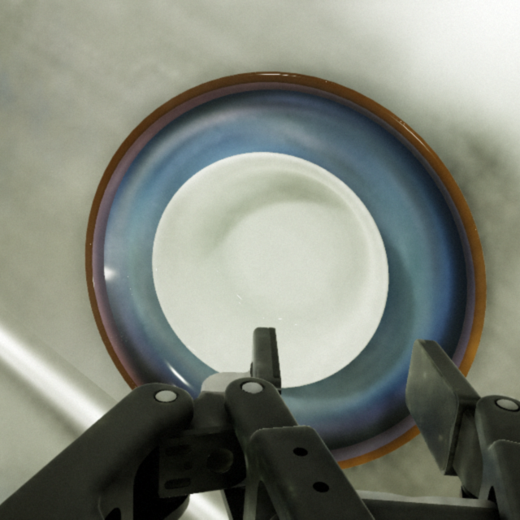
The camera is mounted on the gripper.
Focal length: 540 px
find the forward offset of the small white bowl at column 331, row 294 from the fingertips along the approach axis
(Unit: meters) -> 0.130 meters
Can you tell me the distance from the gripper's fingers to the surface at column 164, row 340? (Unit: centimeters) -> 19.2 centimeters
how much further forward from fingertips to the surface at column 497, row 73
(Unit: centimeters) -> 12.5 centimeters
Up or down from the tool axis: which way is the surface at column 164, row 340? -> Down
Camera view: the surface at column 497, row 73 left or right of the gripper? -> Right
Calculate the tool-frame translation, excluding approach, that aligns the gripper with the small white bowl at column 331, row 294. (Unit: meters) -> Right by 0.016 meters, then down by 0.023 meters
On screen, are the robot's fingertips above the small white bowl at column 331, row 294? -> No
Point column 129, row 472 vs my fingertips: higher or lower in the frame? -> Lower
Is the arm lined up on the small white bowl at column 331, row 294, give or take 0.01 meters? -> No
